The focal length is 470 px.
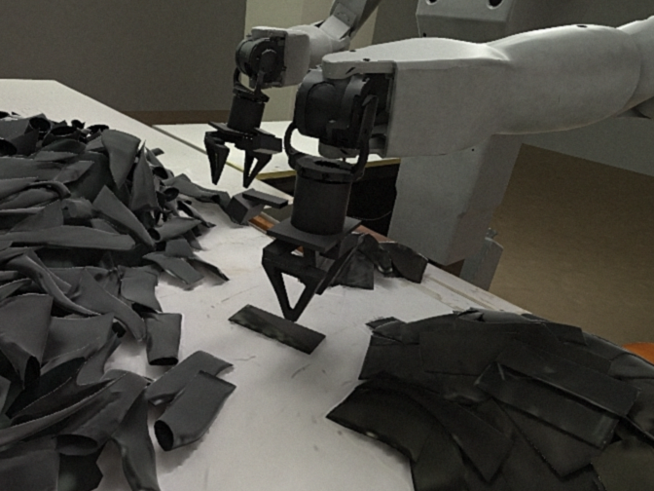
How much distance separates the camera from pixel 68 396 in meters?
0.351

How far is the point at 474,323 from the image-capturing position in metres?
0.578

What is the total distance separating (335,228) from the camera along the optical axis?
0.488 meters

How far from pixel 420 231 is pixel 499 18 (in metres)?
0.427

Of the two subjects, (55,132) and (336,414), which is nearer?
(336,414)

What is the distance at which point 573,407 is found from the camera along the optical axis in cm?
44.3

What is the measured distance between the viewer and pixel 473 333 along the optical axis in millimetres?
553

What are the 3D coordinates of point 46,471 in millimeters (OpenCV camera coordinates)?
(-202, 162, 316)

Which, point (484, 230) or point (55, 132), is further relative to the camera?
point (484, 230)

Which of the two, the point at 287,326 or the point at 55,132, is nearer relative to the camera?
the point at 287,326

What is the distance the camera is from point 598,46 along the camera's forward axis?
0.502 meters

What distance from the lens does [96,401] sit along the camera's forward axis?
1.216 ft

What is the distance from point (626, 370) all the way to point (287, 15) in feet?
7.533

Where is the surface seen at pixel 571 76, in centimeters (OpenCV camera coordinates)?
(23.4, -16.1, 49.1)

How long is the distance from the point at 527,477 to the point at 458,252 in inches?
27.33

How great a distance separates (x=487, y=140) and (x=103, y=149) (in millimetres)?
680

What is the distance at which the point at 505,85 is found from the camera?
473 millimetres
